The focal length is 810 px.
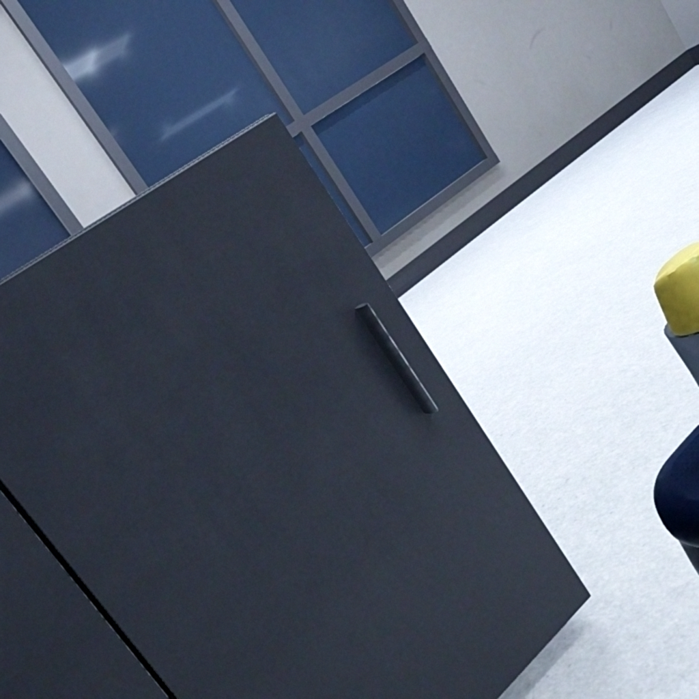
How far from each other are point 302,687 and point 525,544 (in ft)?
0.99

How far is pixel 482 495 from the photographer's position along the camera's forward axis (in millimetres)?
916

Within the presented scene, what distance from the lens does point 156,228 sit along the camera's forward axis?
785mm

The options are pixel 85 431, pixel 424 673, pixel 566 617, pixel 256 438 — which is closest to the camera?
pixel 85 431

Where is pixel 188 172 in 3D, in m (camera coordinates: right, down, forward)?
(-0.160, -0.176, 0.801)

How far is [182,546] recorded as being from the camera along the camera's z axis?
2.555 feet

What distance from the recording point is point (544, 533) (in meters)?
0.95

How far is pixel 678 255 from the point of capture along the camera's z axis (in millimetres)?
196

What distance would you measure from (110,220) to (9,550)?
0.32m

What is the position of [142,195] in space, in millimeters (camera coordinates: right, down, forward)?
(-201, -149, 782)

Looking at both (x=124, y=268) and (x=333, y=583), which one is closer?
(x=124, y=268)

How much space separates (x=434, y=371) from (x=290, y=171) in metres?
0.27

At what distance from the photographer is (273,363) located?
2.708ft

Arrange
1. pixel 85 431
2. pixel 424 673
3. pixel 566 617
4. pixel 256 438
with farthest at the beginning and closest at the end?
pixel 566 617 > pixel 424 673 > pixel 256 438 > pixel 85 431

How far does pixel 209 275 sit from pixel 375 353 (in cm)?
19.7

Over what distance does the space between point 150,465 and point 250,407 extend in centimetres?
11.2

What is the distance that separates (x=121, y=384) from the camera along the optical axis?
0.76m

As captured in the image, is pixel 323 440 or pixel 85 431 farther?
pixel 323 440

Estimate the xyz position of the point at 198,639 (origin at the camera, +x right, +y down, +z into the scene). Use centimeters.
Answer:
(-14.6, 28.0, 78.0)

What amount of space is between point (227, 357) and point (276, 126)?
0.25 meters

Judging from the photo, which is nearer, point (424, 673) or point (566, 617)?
point (424, 673)

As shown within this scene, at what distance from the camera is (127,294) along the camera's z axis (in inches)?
30.35

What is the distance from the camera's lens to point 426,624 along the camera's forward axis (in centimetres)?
87.9
